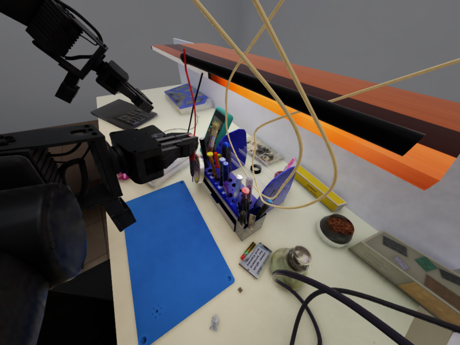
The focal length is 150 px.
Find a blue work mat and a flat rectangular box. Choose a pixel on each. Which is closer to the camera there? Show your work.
Blue work mat: at (170, 214), depth ≈ 42.3 cm
Flat rectangular box: at (444, 290), depth ≈ 27.7 cm
Comparison: 27.7 < 42.3
Closer to the camera: flat rectangular box
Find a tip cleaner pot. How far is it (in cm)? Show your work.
Position in the image: (343, 230)
Opposite edges: (323, 240), (348, 219)
Apparent size = √((348 - 323)² + (240 - 219)²) = 33 px
Physical size ≈ 8.0 cm
Depth = focal length × physical size / apparent size = 150 × 8.0 / 33 = 36.4 cm
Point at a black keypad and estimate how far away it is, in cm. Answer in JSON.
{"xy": [122, 111], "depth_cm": 84.4}
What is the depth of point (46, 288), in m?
0.095
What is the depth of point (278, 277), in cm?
30.5
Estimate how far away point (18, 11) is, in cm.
28.7
